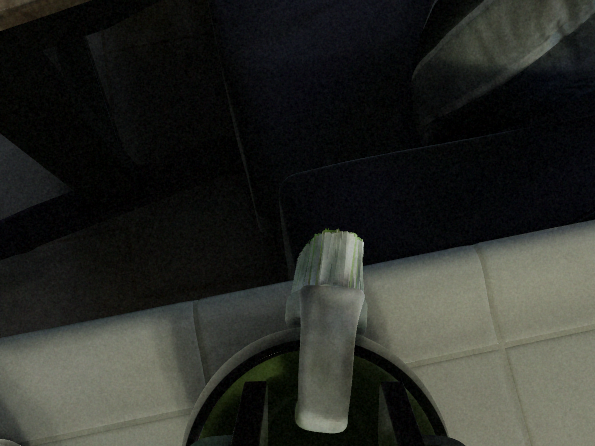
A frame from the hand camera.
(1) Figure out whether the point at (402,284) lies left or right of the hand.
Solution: right
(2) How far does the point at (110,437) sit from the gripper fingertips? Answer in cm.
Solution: 15.6 centimeters
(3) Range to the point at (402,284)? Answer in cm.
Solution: 29.9 centimeters
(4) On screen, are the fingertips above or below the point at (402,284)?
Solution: below
